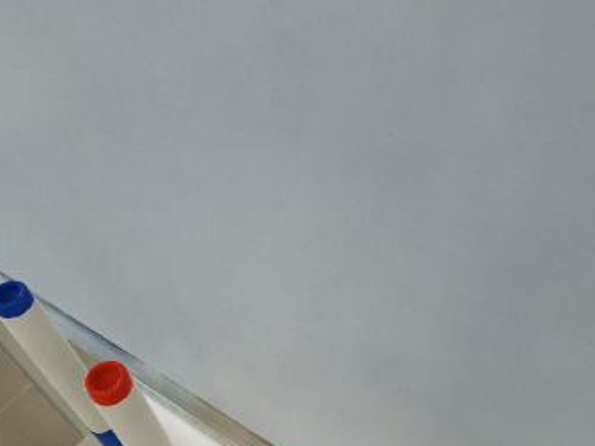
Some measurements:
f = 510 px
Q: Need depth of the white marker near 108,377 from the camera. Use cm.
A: 11.8 cm
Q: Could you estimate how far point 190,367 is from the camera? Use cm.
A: 17.6 cm
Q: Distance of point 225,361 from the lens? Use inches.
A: 6.0 in
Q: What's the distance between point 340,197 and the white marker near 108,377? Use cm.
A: 7.6 cm
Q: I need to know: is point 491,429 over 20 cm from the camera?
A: No
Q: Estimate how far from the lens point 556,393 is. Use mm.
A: 79 mm
